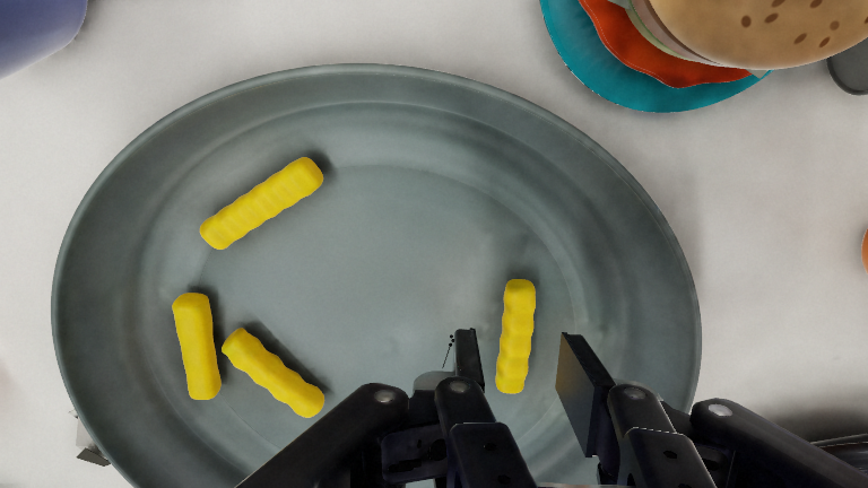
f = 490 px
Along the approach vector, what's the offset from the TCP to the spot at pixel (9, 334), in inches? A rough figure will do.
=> Approximately 2 in.
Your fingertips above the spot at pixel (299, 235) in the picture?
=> No.
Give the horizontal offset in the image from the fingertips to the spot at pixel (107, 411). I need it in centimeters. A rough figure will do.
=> 17 cm to the left.
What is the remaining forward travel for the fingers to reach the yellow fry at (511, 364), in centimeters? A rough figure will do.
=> Approximately 4 cm.
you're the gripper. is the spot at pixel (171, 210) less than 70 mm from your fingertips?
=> No.
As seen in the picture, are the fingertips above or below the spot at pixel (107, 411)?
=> Above.
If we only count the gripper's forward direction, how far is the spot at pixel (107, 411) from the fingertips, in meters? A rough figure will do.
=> Approximately 0.03 m.
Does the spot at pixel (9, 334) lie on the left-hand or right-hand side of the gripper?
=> Left.
